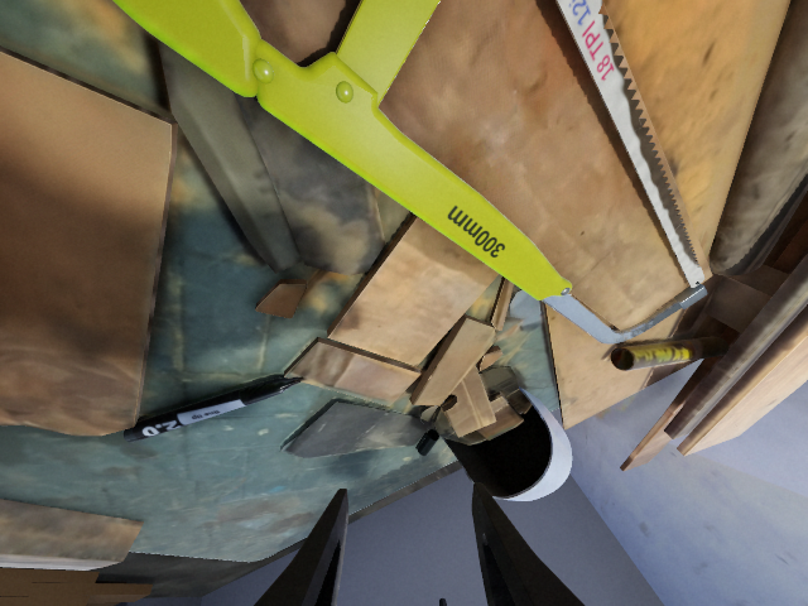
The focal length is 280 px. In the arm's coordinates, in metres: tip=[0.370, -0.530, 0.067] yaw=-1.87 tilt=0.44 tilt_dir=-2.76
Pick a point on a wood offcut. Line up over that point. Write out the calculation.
Wood offcut: pixel (457, 344)
Spot straight below the gripper: (364, 327)
Offset right in the image ≈ 0.072 m
Offset up in the image ≈ -0.036 m
Image right, in the arm's axes = (cos(yaw), sin(yaw)) = (cos(-1.87), sin(-1.87)) = (-0.295, -0.956)
Image up, in the arm's axes = (-sin(yaw), cos(yaw)) = (0.956, -0.295)
Move = offset right · image right + offset up · image up = 0.072 · (-0.295, -0.956) + (-0.036) · (0.956, -0.295) = (-0.056, -0.058) m
Goal = tip + move = (0.370, -0.530) + (-0.056, -0.058) = (0.314, -0.588) m
Distance to move = √((-0.056)² + (-0.058)²) = 0.081 m
Already lined up (within 0.02 m)? 0.081 ≥ 0.02, so no
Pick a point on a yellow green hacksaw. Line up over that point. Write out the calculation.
Yellow green hacksaw: pixel (336, 114)
Spot straight below the gripper: (364, 327)
Offset right in the image ≈ -0.002 m
Offset up in the image ≈ 0.120 m
Image right, in the arm's axes = (cos(yaw), sin(yaw)) = (cos(-1.87), sin(-1.87)) = (-0.295, -0.956)
Image up, in the arm's axes = (-sin(yaw), cos(yaw)) = (0.956, -0.295)
Move = offset right · image right + offset up · image up = -0.002 · (-0.295, -0.956) + 0.120 · (0.956, -0.295) = (0.115, -0.033) m
Goal = tip + move = (0.370, -0.530) + (0.115, -0.033) = (0.485, -0.563) m
Distance to move = √(0.115² + (-0.033)²) = 0.120 m
Already lined up (within 0.02 m)? 0.120 ≥ 0.02, so no
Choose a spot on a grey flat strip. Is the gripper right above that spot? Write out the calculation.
Grey flat strip: pixel (192, 99)
Spot straight below the gripper: (364, 327)
Offset right in the image ≈ -0.051 m
Offset up in the image ≈ 0.124 m
Image right, in the arm's axes = (cos(yaw), sin(yaw)) = (cos(-1.87), sin(-1.87)) = (-0.295, -0.956)
Image up, in the arm's axes = (-sin(yaw), cos(yaw)) = (0.956, -0.295)
Move = offset right · image right + offset up · image up = -0.051 · (-0.295, -0.956) + 0.124 · (0.956, -0.295) = (0.134, 0.012) m
Goal = tip + move = (0.370, -0.530) + (0.134, 0.012) = (0.504, -0.518) m
Distance to move = √(0.134² + 0.012²) = 0.135 m
Lined up (within 0.02 m)? 0.135 ≥ 0.02, so no
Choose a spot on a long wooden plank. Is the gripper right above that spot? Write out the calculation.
Long wooden plank: pixel (756, 337)
Spot straight below the gripper: (364, 327)
Offset right in the image ≈ 0.349 m
Offset up in the image ≈ -0.056 m
Image right, in the arm's axes = (cos(yaw), sin(yaw)) = (cos(-1.87), sin(-1.87)) = (-0.295, -0.956)
Image up, in the arm's axes = (-sin(yaw), cos(yaw)) = (0.956, -0.295)
Move = offset right · image right + offset up · image up = 0.349 · (-0.295, -0.956) + (-0.056) · (0.956, -0.295) = (-0.156, -0.317) m
Goal = tip + move = (0.370, -0.530) + (-0.156, -0.317) = (0.214, -0.847) m
Distance to move = √((-0.156)² + (-0.317)²) = 0.353 m
Lined up (within 0.02 m)? 0.353 ≥ 0.02, so no
